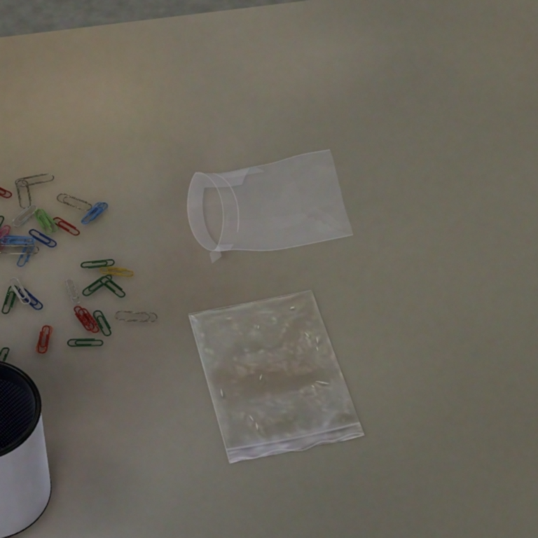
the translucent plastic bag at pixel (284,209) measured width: 0.12 m
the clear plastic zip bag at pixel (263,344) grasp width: 0.10 m
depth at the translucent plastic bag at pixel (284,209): 1.44 m
